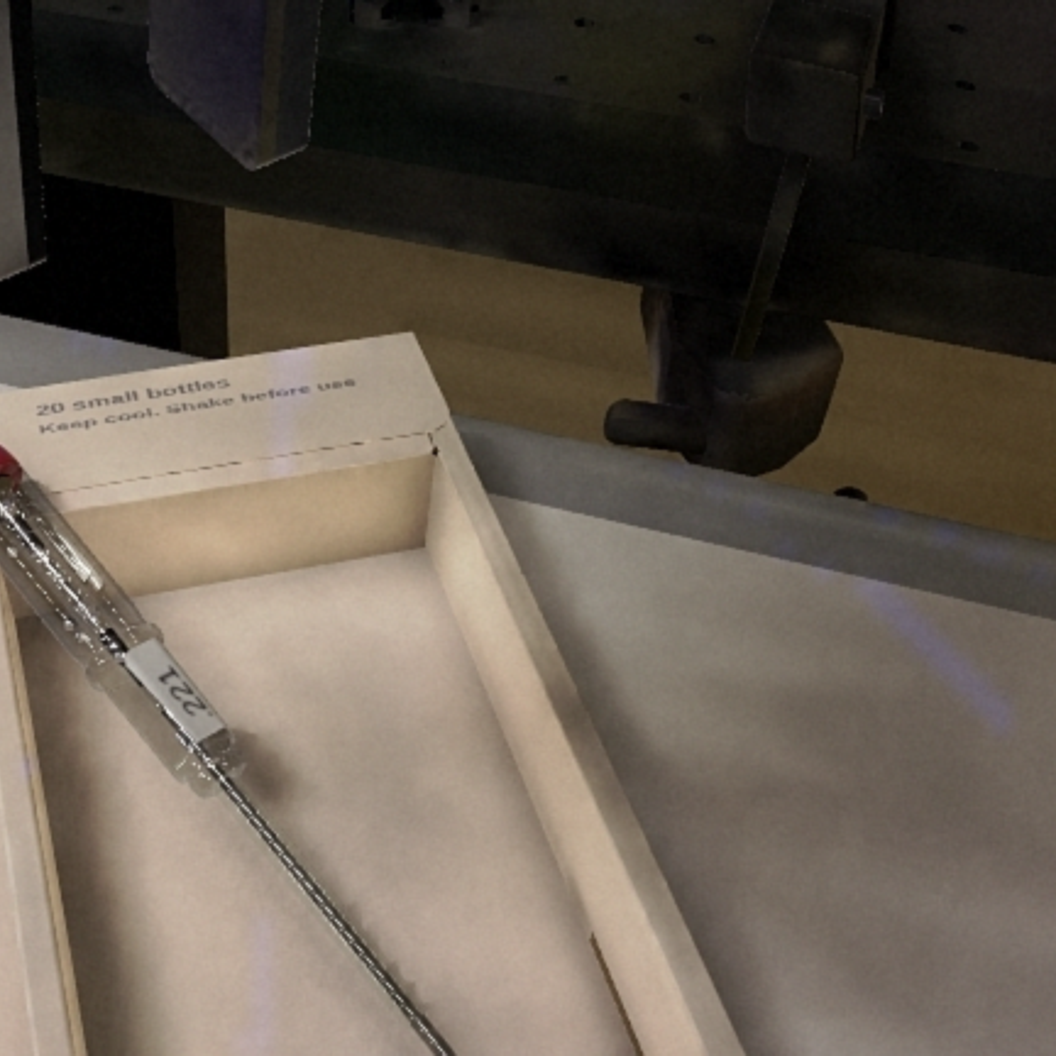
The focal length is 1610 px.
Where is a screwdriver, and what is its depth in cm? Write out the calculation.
Position in the image: (81, 607)
Edges: (176, 779), (231, 732)
Span in pixels = √((231 - 176)² + (779 - 732)²) = 72 px
Physical span ≈ 1.2 cm
Depth = focal length · physical span / span in pixels = 1610 · 1.2 / 72 = 26.8 cm
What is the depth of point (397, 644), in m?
0.315
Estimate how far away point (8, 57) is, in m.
0.148
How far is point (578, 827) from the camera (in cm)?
26.8
